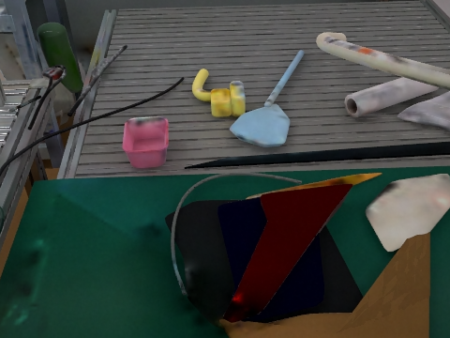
Input: need width of the pink basket at x=143, y=145
Measure in cm. A rough figure will do. Write numbers in words.
Output: Eight centimetres
Input: Using depth, how far is the yellow toy at x=219, y=98 from the pink basket at x=143, y=145 (cm)? A rough figure will do. Write numbers in words.
Output: Eighteen centimetres
Input: how far away is the white tube at x=391, y=91 from the camera in this shot
Measure in cm. A rough figure will do. Write numbers in words.
Output: One hundred three centimetres
